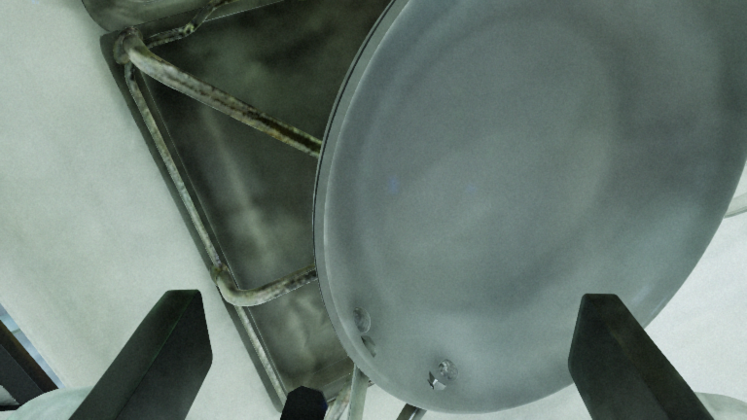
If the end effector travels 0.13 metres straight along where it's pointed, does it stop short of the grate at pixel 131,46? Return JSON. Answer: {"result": false}
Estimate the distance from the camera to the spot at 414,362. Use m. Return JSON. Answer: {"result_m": 0.20}
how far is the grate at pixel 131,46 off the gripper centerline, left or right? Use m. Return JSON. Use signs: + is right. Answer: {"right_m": -0.08}
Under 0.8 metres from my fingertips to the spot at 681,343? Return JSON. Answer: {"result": true}
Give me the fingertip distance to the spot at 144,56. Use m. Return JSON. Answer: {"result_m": 0.11}
